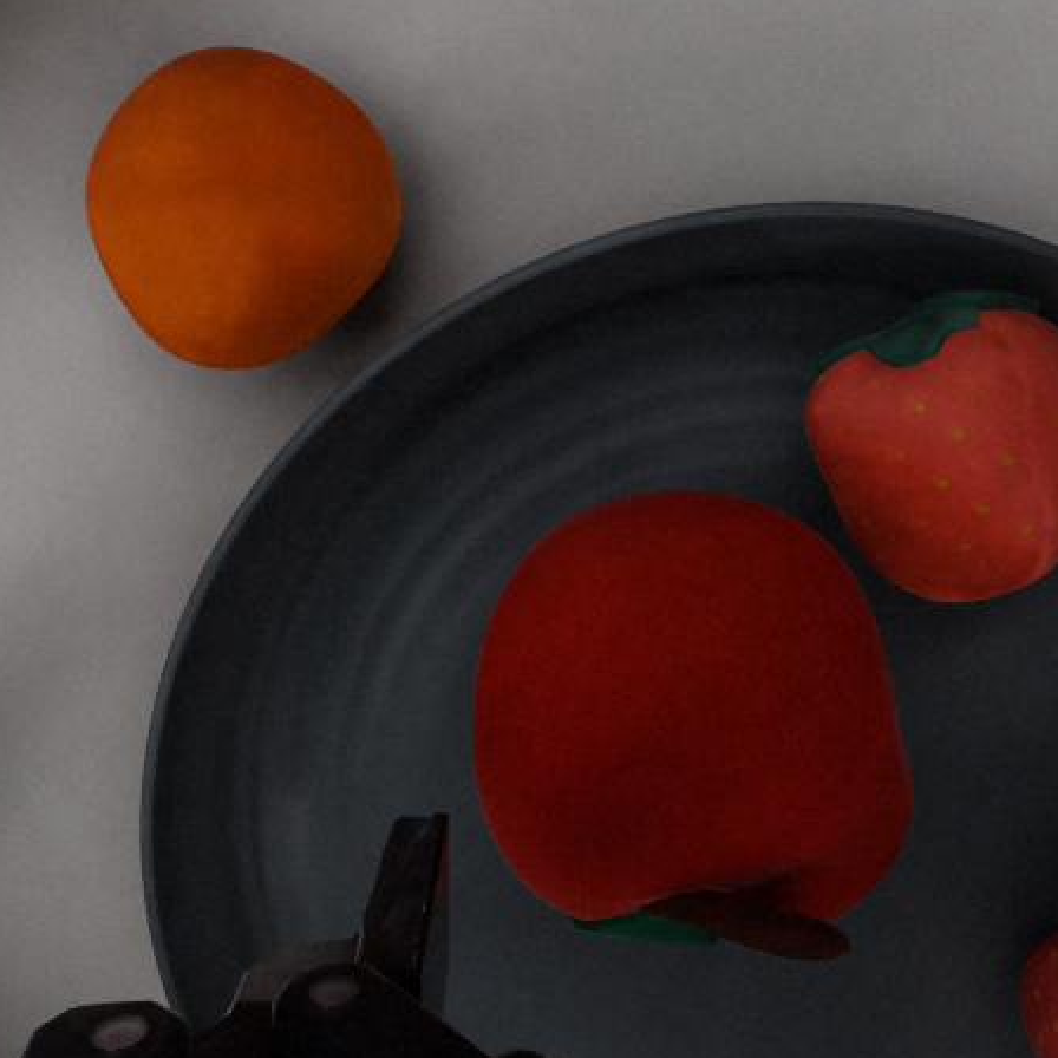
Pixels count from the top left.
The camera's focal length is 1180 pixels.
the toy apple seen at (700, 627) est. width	70 millimeters
